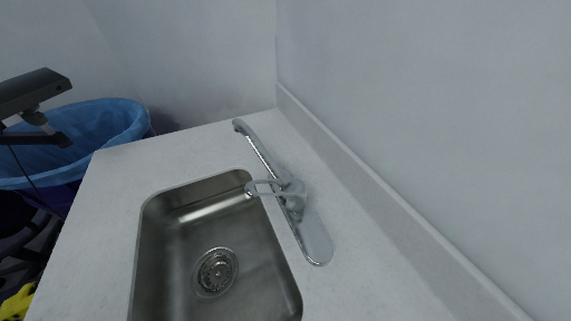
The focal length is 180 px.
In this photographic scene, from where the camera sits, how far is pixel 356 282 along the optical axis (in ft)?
1.04

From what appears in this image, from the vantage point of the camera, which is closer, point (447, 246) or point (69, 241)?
point (447, 246)

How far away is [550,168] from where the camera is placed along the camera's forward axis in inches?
6.37

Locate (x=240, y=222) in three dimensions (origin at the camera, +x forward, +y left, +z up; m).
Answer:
(0.554, 0.138, -0.189)

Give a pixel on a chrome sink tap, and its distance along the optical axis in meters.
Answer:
(258, 147), 0.392 meters

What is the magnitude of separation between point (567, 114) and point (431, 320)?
0.32 meters

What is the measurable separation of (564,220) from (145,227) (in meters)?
0.65

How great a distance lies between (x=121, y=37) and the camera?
79.3cm

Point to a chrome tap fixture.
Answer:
[294,191]

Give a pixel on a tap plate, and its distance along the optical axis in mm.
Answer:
(312,247), 347 mm

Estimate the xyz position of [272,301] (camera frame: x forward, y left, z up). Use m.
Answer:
(0.417, 0.029, -0.324)

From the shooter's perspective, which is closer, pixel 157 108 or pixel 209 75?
pixel 209 75

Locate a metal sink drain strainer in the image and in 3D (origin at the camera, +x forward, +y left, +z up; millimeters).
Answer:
(214,266), at (497, 194, -292)

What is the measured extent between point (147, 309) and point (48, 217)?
1.05m

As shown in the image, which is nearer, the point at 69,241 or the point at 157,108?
the point at 69,241

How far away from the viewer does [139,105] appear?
32.76 inches

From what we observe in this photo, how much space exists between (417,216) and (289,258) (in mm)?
233

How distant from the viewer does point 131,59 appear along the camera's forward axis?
0.86 m

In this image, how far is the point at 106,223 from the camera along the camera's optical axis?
40.0 centimetres

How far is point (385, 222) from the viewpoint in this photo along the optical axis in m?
0.36

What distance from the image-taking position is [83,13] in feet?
2.50
